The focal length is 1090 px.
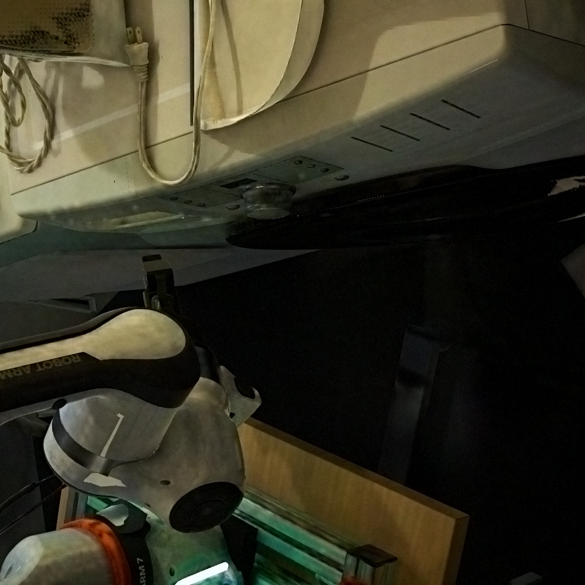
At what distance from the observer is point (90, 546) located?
44.81 inches

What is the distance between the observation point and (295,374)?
2377 mm

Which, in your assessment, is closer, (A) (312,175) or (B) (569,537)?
(A) (312,175)

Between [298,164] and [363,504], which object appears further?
[363,504]

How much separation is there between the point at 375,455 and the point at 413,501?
43.55 inches

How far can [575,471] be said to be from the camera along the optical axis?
6.391ft

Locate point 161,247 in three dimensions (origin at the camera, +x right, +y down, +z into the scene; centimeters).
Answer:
(-21.6, -7.5, 180.2)

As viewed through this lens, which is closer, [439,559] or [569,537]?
[439,559]

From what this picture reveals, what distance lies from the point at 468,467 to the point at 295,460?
0.919 metres

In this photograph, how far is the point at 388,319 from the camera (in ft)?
7.240

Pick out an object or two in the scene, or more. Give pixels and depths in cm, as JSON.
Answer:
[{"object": "iron power cord", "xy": [141, 54], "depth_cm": 111.0}]

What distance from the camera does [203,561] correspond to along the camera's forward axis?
121.1cm

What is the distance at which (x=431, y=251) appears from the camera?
6.995ft

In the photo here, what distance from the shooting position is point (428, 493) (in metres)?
2.158

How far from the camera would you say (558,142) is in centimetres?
104.7

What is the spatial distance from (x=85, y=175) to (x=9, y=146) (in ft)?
0.483

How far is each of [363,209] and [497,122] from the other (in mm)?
215

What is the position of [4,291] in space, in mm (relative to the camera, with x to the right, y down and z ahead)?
(-515, -2, 1955)
